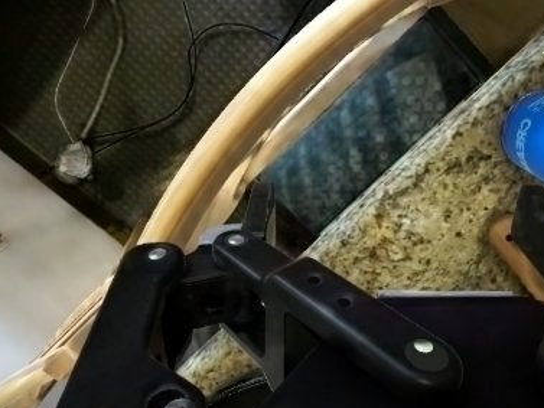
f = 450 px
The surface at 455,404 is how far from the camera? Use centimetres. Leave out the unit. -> 7.2
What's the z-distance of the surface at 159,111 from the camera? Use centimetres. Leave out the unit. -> 139.5
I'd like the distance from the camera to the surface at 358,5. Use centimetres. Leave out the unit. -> 29.9
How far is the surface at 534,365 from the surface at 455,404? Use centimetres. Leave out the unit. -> 1.7
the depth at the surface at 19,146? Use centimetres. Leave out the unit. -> 142.6
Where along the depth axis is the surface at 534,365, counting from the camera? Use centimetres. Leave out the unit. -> 7.6
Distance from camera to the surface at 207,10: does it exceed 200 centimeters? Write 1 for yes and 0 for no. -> 0
